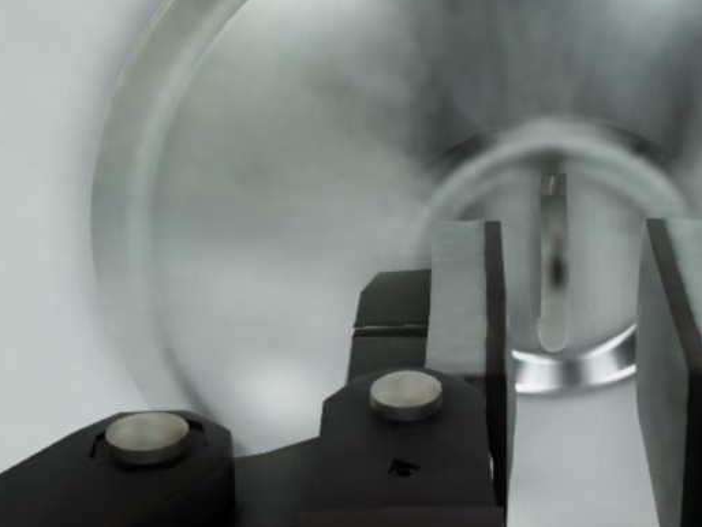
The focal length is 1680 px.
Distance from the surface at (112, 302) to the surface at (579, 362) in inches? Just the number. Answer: 2.1
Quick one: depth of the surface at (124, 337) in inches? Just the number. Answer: 7.5
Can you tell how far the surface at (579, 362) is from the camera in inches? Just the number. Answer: 7.4
